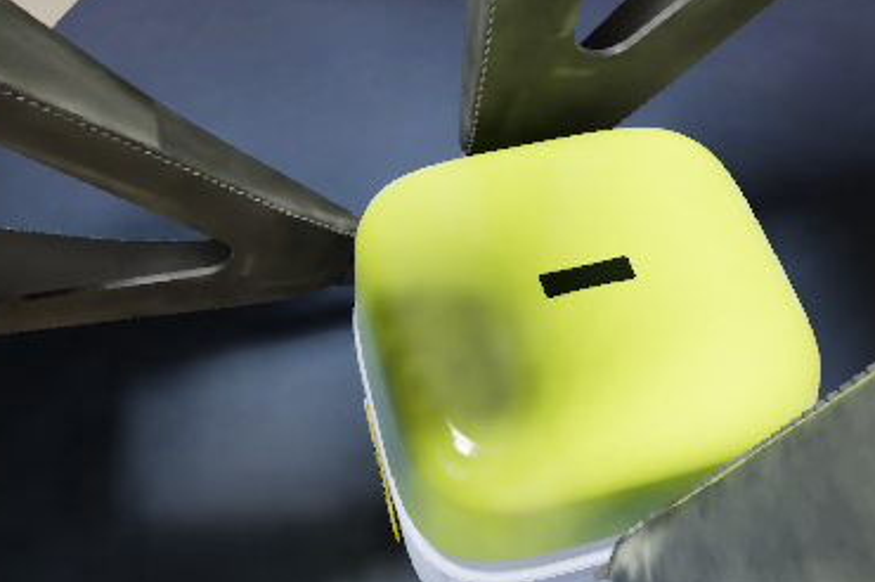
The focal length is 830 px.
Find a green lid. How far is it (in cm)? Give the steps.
Location: (538, 263)
Opposite edges: (369, 390), (789, 284)
Size in the image = √((789 − 369)² + (390 − 284)²) = 433 px
Real size ≈ 4.3 cm
Distance from the camera = focal length × real size ÷ size in the image = 830 × 4.3 ÷ 433 = 8.2 cm
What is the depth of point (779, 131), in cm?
16.5
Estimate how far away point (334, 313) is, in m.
0.142
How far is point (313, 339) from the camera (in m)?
0.139
